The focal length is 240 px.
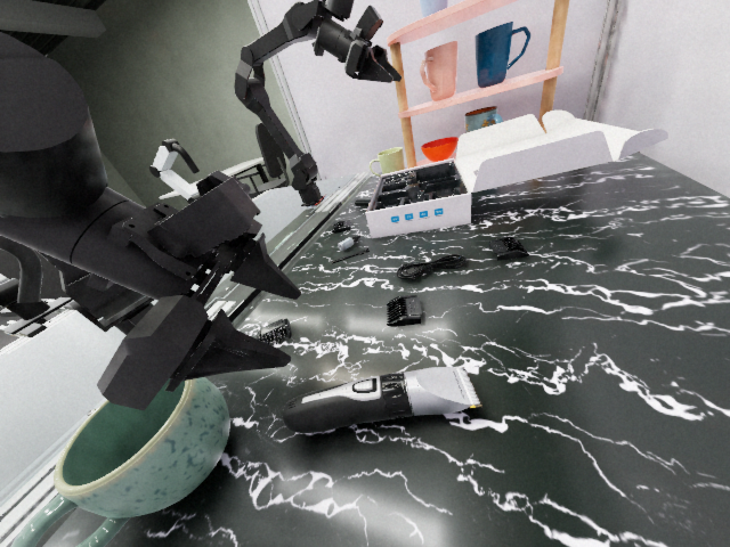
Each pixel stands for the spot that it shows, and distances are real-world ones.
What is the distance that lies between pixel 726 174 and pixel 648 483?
519 millimetres

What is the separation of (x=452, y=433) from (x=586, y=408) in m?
0.111

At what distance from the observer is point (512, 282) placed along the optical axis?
334 mm

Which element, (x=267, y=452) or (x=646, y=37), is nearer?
(x=267, y=452)

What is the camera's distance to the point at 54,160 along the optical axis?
10.2cm

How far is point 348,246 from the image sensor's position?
1.736 ft

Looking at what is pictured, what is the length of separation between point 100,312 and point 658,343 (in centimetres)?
66.4

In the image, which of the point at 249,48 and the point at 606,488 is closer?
the point at 606,488

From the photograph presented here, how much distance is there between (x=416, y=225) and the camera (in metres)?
0.507

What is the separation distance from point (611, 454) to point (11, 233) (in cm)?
41.6

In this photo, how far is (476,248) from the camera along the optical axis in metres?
0.415

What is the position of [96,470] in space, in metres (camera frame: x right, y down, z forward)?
(-0.235, 0.172, 0.213)

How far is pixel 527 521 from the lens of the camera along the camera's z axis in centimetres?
16.1

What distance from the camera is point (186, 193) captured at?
104.2 cm

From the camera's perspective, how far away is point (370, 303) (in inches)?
14.67

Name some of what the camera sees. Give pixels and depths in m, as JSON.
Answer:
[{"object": "white box", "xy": [478, 163], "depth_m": 0.570}, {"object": "pink mug", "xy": [443, 68], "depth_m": 0.638}, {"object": "dark blue mug", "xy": [501, 37], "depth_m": 0.575}]

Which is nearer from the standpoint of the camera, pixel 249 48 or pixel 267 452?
pixel 267 452

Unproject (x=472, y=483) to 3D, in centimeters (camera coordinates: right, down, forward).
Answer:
(8.1, 15.7, 18.2)
